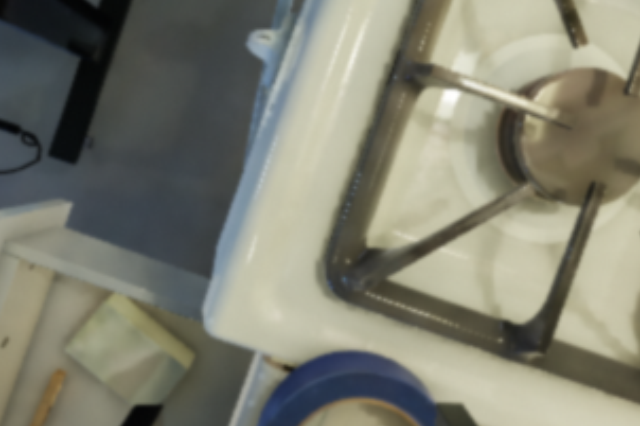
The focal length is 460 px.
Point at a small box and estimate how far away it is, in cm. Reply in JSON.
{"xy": [143, 352], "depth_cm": 40.2}
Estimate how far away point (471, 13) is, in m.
0.293
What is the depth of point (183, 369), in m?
0.403
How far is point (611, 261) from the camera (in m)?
0.296
